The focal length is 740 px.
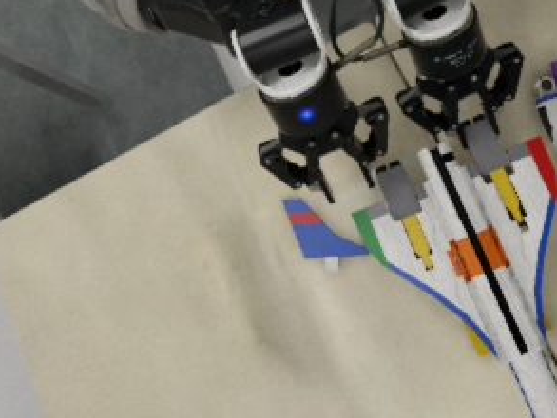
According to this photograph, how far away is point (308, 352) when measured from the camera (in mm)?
940

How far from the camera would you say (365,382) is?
922mm

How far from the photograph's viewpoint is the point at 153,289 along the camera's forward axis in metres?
0.990

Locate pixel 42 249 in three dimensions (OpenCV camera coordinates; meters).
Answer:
(-0.320, 0.053, 1.029)

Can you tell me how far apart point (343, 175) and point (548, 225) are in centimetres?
26.5

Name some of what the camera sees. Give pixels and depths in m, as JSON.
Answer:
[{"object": "engine", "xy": [493, 152], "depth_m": 0.808}, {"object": "wing", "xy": [533, 168], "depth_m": 0.794}, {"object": "fin", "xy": [314, 228], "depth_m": 0.940}, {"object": "fuselage", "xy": [459, 200], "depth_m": 0.802}]

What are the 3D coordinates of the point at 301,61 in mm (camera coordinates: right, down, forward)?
(21, -138, 683)

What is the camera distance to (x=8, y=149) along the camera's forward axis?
2068 mm

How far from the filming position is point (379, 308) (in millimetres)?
924

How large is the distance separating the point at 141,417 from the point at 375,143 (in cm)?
48.2

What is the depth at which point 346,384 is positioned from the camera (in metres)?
0.927

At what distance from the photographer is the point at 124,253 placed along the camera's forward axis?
1003 mm

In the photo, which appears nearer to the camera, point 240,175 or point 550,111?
point 550,111

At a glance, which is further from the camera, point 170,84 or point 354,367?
point 170,84

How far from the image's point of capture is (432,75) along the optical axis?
719 millimetres

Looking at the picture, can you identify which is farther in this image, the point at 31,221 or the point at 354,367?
the point at 31,221

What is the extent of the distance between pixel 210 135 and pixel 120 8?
253 millimetres

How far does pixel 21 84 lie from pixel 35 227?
46.15 inches
